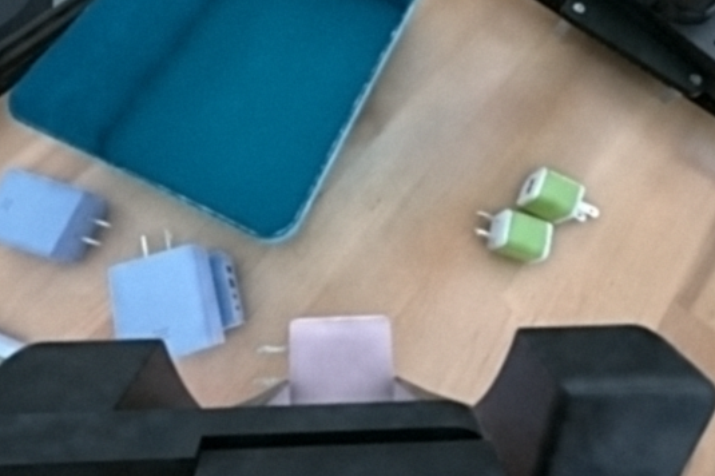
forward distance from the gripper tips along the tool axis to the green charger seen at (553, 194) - 11.8 centimeters.
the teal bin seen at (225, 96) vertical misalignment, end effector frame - 9.0 centimeters up.
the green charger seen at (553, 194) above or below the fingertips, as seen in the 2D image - Above.
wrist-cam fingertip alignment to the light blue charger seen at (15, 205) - 20.0 centimeters left / 3.6 centimeters up.
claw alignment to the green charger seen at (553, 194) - 14.9 centimeters right / 3.3 centimeters up.
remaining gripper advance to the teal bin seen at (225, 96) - 19.1 centimeters.
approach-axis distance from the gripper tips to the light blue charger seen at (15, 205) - 10.6 centimeters.
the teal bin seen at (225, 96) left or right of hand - Left.
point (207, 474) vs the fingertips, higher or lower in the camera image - Lower.
